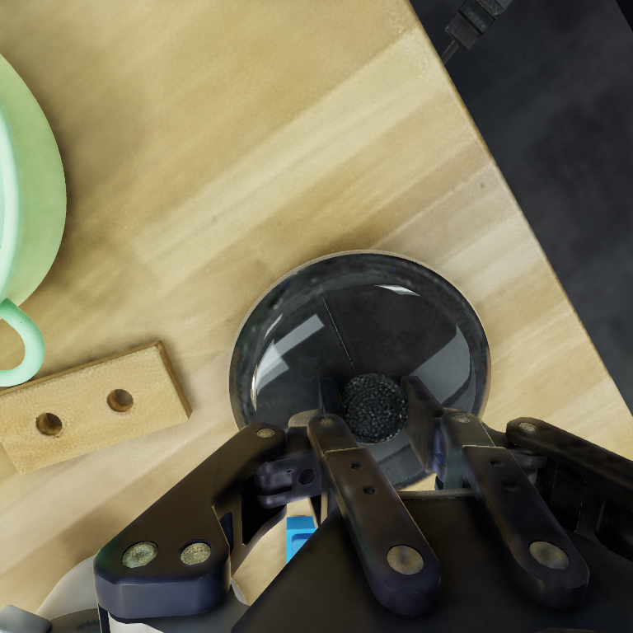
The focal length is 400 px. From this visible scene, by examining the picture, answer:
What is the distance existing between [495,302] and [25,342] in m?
0.206

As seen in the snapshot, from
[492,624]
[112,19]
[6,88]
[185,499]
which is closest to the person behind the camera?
[492,624]

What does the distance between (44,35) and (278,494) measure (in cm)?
19.9

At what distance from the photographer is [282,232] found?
0.189m

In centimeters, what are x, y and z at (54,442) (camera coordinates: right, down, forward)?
(-12.8, 6.1, 19.7)

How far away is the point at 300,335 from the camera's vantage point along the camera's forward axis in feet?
0.545

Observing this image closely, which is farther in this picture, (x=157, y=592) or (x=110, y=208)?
(x=110, y=208)

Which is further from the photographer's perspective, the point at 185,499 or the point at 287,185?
the point at 287,185

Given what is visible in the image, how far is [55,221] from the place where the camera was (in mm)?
163

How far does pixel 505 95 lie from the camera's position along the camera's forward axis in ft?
2.921

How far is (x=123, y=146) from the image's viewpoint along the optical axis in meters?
0.175

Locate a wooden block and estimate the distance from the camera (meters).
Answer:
[93,428], 0.196 meters

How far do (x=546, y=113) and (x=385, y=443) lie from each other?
101.5 cm

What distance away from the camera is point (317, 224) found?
7.44 inches

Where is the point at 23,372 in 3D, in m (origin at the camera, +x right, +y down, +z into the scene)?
(-0.109, 0.021, 0.149)

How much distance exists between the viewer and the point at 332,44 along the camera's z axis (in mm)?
171

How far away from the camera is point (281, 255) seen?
191mm

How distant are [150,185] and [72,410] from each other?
113mm
